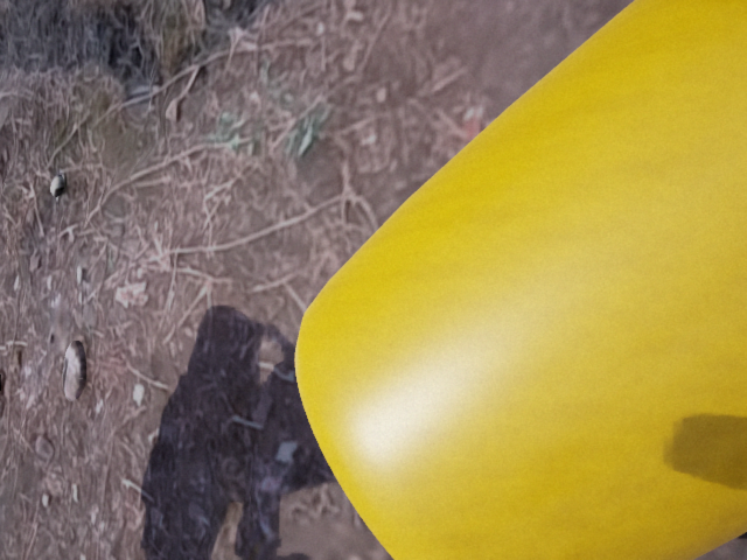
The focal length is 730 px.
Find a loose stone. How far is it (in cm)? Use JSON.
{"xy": [75, 358], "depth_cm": 59.7}
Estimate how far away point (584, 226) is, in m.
0.161
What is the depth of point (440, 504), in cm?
17.3
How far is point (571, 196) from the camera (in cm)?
16.5
